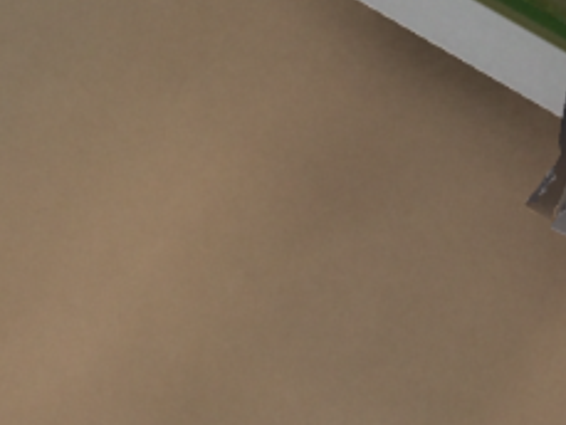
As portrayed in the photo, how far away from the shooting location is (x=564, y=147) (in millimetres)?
289

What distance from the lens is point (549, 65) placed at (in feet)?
1.064

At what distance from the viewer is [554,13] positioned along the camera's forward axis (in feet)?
1.040

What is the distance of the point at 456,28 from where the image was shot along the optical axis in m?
0.331
